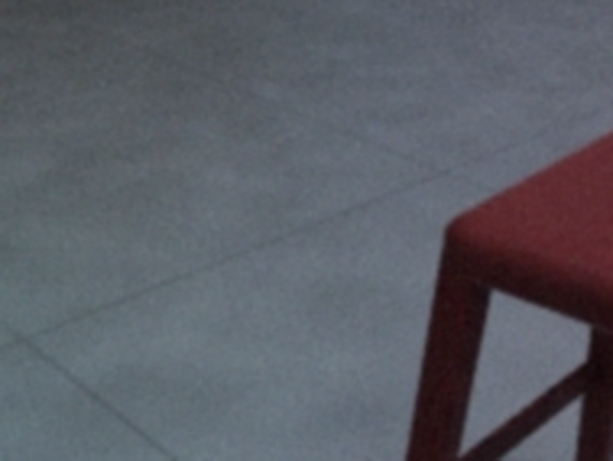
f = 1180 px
### Which one is closer up, pixel (21, 443) or pixel (394, 212)?
(A) pixel (394, 212) (B) pixel (21, 443)
B

### What distance is pixel (371, 251) from the camera at?
(A) 8.8 ft (B) 5.9 ft
B

### What is the distance between pixel (504, 316) and pixel (462, 228), measured point to point?
(A) 5.6 ft (B) 2.6 ft
B

### Order pixel (504, 316) and pixel (458, 355) by distance to the camera: which is closest?
(A) pixel (504, 316) (B) pixel (458, 355)
B

### What is the distance between pixel (21, 443) and pixel (394, 212), measured point to point?
(A) 3.7 ft (B) 2.5 ft
B

### Which of pixel (374, 397) or pixel (462, 228) is the shorter distance from the camera?
(A) pixel (462, 228) (B) pixel (374, 397)
A

### Please estimate how far pixel (458, 355) lies from pixel (371, 251).
(A) 5.8 ft (B) 3.1 ft
B

